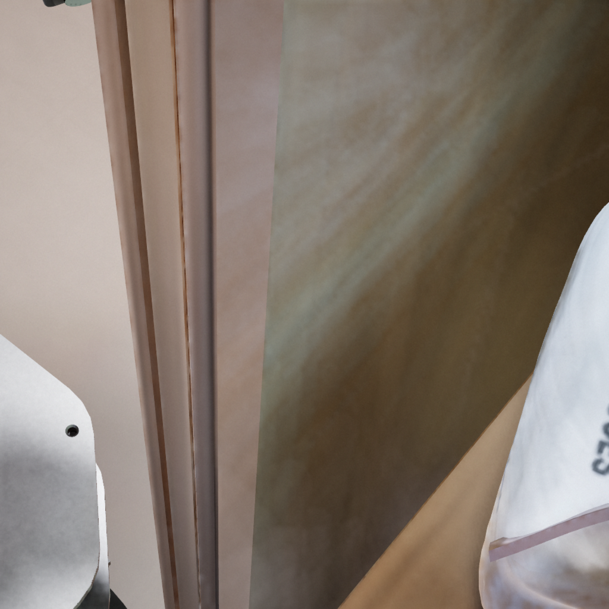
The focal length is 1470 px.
camera range to the spot at [362, 309] = 20.4 inches
camera range to the spot at [352, 323] = 20.5 inches
camera range to the spot at [185, 96] = 11.1 inches
